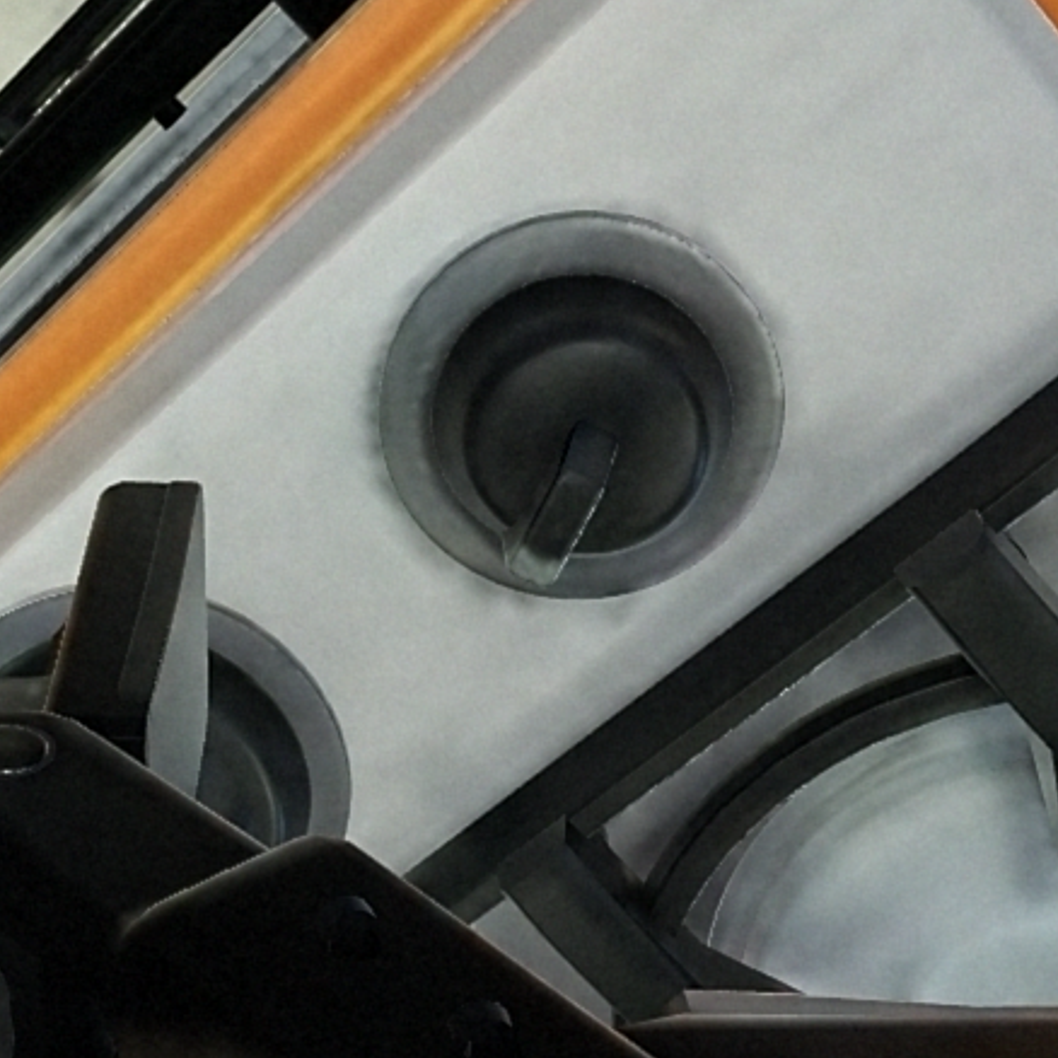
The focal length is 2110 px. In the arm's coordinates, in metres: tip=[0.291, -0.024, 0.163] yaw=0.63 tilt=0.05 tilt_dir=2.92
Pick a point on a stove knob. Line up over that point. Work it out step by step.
Stove knob: pixel (561, 363)
Going straight down, the gripper lands at: (661, 237)
Error right in the picture ≈ -0.012 m
Error up in the picture ≈ -0.013 m
Picture right, in the arm's axes = (cos(yaw), sin(yaw)) = (cos(0.63), sin(0.63)) = (0.808, 0.589)
Picture up, in the arm's axes = (-sin(yaw), cos(yaw)) = (-0.589, 0.808)
Move = error right × picture right + error up × picture up = -0.012 × (0.808, 0.589) + (-0.013) × (-0.589, 0.808) = (-0.002, -0.018) m
Target = tip + move = (0.291, -0.024) + (-0.002, -0.018) = (0.289, -0.042) m
Distance to move = √((-0.002)² + (-0.018)²) = 0.018 m
Lined up before moving (within 0.02 m)? 0.018 < 0.02, so yes
